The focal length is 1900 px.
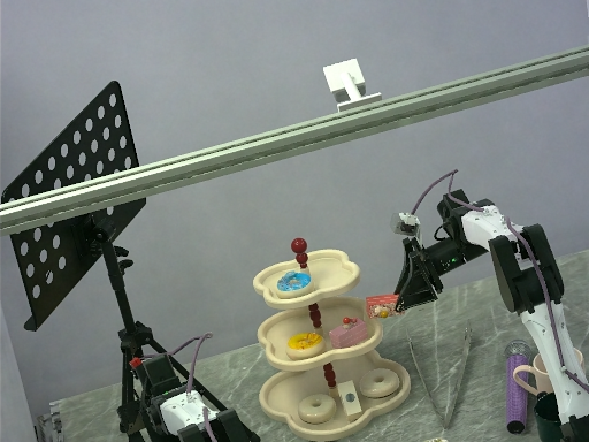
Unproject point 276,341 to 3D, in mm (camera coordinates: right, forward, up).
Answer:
(-33, 3504, -222)

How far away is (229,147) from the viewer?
7.806 feet

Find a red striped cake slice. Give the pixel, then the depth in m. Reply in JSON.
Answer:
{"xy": [377, 306], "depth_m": 3.420}

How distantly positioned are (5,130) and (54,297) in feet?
1.50

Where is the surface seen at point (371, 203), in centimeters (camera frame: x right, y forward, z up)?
(15.0, 371.2, 3.5)

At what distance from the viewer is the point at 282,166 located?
363.5cm

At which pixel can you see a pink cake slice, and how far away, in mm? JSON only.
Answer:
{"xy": [349, 328], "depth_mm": 3427}

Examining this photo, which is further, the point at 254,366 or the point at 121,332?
the point at 254,366

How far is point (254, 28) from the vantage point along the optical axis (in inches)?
137.38

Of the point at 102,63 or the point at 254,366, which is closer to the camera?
the point at 102,63

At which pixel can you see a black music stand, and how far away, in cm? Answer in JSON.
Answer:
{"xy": [94, 226], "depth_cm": 323.4}

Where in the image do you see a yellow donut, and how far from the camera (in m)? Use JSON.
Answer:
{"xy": [312, 347], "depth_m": 3.408}

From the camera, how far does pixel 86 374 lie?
3.77 metres

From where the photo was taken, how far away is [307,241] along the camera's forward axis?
3.72 m

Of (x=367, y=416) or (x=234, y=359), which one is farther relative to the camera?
(x=234, y=359)

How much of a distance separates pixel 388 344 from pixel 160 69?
693mm

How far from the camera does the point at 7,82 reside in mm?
3440

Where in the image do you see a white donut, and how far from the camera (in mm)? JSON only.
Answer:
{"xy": [382, 386], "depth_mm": 3493}

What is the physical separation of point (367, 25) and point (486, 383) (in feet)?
2.29

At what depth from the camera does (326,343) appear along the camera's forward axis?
11.272 feet

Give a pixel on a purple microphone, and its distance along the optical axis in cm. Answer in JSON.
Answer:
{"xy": [517, 412], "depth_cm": 334.0}

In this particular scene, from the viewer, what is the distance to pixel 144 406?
120.08 inches

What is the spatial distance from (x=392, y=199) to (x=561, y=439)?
0.79 metres
